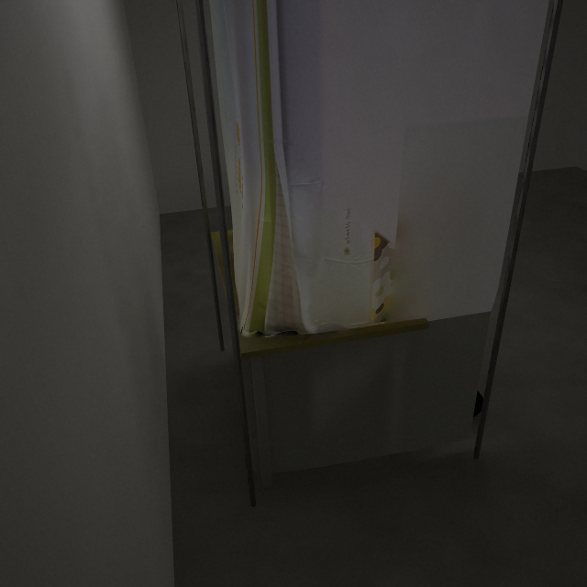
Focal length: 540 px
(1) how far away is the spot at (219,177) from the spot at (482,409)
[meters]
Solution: 1.45
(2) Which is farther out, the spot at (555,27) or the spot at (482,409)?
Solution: spot at (482,409)
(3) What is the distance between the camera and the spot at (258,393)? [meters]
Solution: 2.03
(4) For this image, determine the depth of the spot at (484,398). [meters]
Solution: 2.20
